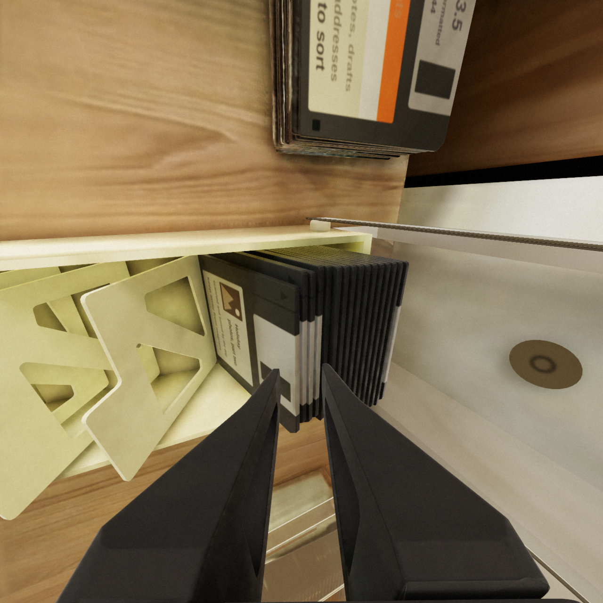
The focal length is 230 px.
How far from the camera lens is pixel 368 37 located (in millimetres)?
108

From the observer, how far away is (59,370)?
136 mm

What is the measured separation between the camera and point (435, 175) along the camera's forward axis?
0.53 m

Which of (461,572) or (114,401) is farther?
(114,401)

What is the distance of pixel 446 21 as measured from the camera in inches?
4.61

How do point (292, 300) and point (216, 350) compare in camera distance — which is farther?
point (216, 350)

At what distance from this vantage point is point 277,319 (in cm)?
10.9

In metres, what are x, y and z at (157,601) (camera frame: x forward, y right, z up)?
(0.029, -0.018, -0.038)

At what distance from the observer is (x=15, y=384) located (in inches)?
3.74

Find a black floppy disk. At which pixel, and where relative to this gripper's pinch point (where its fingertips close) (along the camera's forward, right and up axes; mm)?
(359, 378), offset (19, 33, -7)

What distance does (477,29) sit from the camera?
380 mm

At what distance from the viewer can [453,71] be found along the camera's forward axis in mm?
128

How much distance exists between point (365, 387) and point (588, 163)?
0.47 meters

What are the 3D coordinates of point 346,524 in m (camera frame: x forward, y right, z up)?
(0.071, 0.014, -0.069)

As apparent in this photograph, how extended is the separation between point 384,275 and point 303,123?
8.5 cm

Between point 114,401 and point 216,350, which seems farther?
point 216,350

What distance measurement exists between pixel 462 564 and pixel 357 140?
155mm

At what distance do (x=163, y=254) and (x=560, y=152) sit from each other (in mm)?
560
